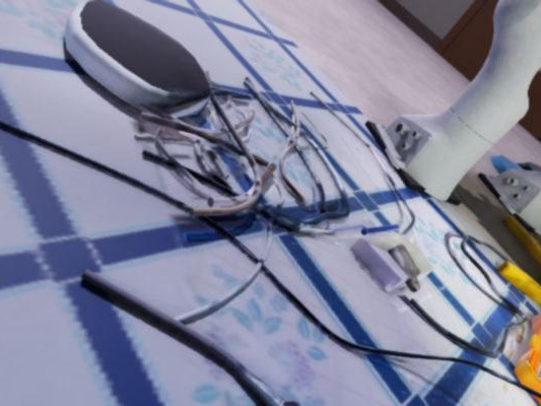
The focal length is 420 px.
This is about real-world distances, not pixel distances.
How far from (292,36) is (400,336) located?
2.937ft

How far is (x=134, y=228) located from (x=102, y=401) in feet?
0.478

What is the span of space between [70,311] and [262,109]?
1.550 feet

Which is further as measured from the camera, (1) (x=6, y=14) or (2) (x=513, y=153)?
(2) (x=513, y=153)

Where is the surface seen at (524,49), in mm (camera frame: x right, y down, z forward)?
(407, -247, 661)

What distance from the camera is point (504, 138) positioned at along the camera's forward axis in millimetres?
2018

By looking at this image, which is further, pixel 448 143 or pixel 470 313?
pixel 448 143

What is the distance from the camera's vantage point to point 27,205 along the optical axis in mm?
327

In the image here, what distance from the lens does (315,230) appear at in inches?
19.85

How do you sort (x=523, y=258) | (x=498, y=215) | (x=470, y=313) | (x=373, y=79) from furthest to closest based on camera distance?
1. (x=373, y=79)
2. (x=498, y=215)
3. (x=523, y=258)
4. (x=470, y=313)

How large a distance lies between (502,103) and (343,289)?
48.9cm

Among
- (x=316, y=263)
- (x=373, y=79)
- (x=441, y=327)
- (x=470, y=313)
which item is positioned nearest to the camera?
(x=316, y=263)

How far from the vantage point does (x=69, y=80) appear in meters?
0.463

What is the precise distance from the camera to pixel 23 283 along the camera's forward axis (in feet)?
0.931

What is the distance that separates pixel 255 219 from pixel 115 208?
0.499 ft

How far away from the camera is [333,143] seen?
29.50 inches

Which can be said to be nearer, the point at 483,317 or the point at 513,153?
the point at 483,317

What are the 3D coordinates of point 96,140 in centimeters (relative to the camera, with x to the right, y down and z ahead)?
(-16.8, -6.1, 41.9)

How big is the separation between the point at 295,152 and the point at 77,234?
374 mm

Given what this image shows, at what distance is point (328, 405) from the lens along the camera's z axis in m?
0.344

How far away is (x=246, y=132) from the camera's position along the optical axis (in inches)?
23.59

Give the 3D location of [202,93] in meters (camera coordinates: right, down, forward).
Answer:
(-0.085, -0.137, 0.536)

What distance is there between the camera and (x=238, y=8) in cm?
102.0
